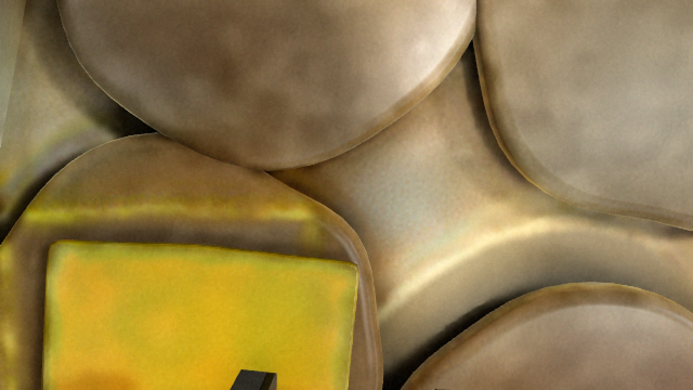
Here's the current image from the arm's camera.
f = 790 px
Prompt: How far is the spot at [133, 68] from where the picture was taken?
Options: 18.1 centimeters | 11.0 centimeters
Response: 18.1 centimeters

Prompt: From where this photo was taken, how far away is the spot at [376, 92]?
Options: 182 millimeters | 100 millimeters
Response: 182 millimeters

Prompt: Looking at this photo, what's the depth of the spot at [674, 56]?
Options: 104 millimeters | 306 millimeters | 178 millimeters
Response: 178 millimeters

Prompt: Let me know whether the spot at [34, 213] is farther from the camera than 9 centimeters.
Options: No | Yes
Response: Yes

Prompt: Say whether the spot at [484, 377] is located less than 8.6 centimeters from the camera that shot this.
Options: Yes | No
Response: No

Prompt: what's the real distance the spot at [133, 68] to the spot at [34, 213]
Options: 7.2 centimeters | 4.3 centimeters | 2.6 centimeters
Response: 4.3 centimeters

